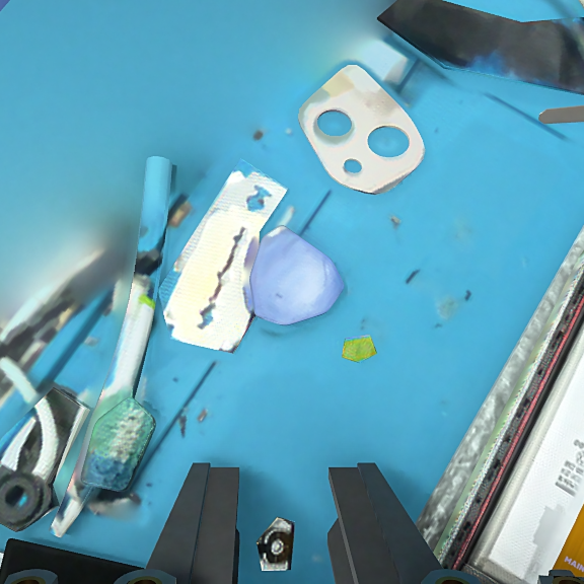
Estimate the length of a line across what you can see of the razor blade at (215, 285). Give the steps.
True span: about 5.7 cm
Opposite edges: (182, 342), (278, 182)
Span in pixels = sqrt((278 - 182)^2 + (342 - 182)^2) = 187 px
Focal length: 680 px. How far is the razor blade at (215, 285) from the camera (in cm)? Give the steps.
Distance from the camera = focal length * true span / span in pixels = 680 * 5.7 / 187 = 20.7 cm
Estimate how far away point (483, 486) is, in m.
0.180
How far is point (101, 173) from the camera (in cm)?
21.1
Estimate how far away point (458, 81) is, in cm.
22.0
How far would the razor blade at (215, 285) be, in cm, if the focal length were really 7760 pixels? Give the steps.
Distance from the camera = focal length * true span / span in pixels = 7760 * 5.7 / 187 = 236.5 cm
